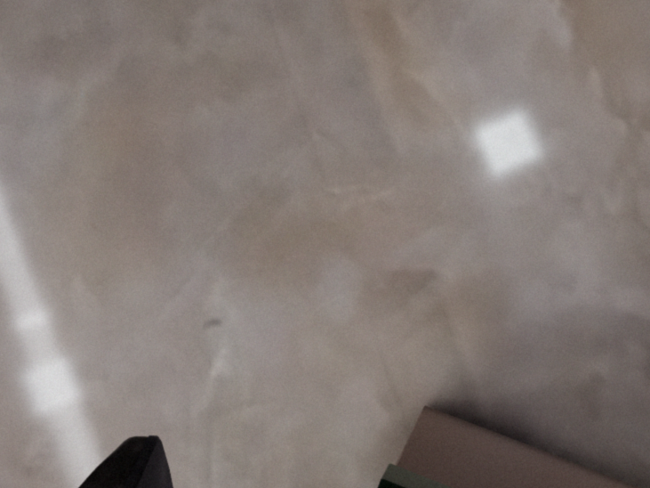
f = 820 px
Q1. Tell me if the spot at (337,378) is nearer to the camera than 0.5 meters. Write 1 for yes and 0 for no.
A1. 1

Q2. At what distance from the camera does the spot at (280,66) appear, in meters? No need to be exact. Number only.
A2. 0.23

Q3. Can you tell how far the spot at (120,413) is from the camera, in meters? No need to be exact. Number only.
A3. 0.24

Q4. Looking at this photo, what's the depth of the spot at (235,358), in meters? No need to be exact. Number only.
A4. 0.23

